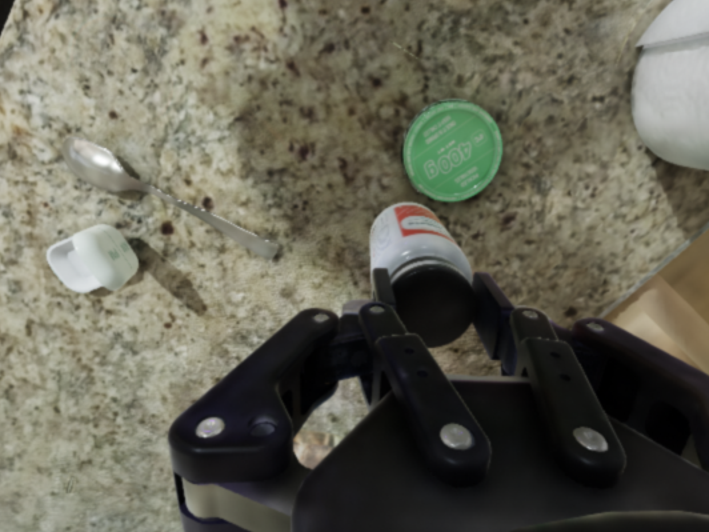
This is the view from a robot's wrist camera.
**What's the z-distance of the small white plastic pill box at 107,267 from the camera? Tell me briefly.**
Depth: 9.9 in.

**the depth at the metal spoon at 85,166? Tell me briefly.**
About 10.8 in.

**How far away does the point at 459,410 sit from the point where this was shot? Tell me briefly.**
Somewhere near 2.9 in.

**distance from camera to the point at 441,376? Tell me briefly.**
About 3.3 in from the camera.

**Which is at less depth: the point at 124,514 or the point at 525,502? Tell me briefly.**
The point at 525,502 is in front.

